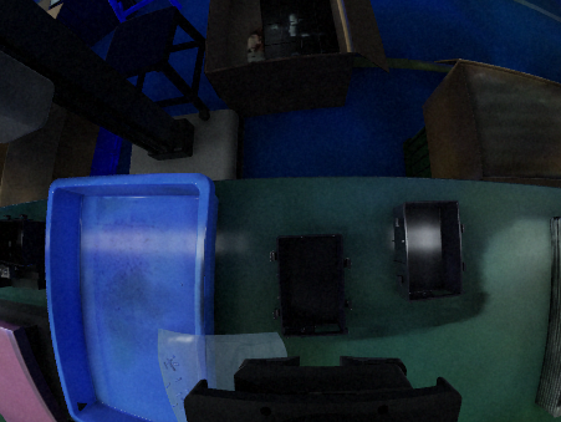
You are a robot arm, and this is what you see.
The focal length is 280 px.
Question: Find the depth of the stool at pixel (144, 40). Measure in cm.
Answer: ~83.3 centimeters

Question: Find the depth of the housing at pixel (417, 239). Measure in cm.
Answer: ~36.2 centimeters

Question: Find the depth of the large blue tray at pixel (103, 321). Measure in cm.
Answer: ~40.6 centimeters

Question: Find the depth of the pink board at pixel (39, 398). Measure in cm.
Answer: ~31.6 centimeters

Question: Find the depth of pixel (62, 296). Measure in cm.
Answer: ~37.5 centimeters

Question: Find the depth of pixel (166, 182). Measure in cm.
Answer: ~33.9 centimeters

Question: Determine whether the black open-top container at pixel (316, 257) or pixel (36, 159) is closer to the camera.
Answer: the black open-top container at pixel (316, 257)

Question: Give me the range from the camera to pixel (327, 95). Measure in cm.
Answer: ~106.1 centimeters

